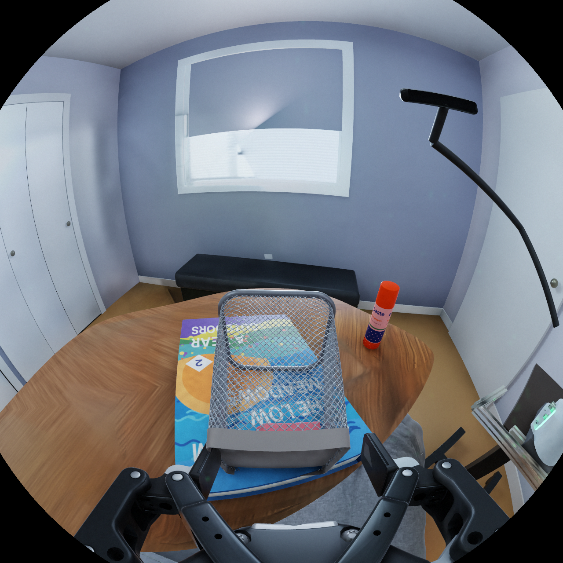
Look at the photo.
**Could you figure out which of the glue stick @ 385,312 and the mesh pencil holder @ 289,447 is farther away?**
It would be the glue stick.

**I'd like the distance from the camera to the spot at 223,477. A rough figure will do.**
The camera is 12 centimeters from the spot at 223,477.

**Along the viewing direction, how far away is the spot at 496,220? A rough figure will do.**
About 106 centimeters.

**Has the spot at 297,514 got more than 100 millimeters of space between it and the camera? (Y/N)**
Y.

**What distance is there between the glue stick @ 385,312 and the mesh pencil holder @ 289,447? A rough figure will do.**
Around 24 centimeters, point to point.

